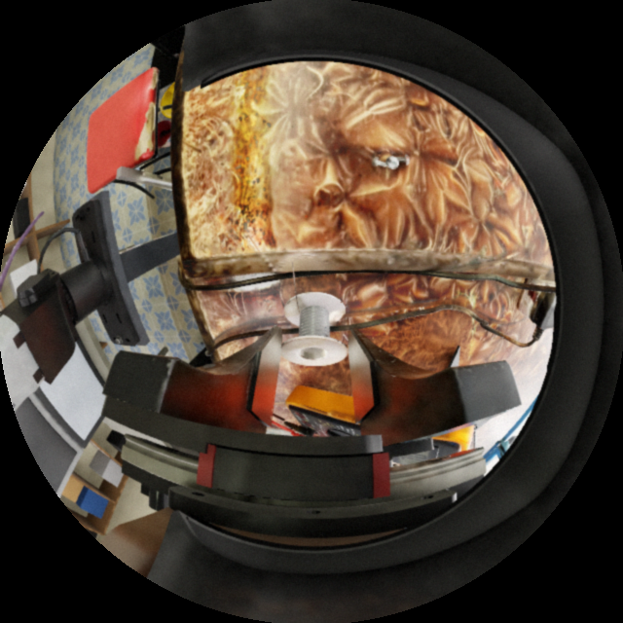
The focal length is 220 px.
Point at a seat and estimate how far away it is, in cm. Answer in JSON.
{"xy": [135, 143], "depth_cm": 33.3}
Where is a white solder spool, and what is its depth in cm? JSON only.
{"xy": [327, 311], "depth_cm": 16.9}
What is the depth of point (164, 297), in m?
1.329
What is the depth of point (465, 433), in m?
0.112
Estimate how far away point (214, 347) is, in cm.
21.4
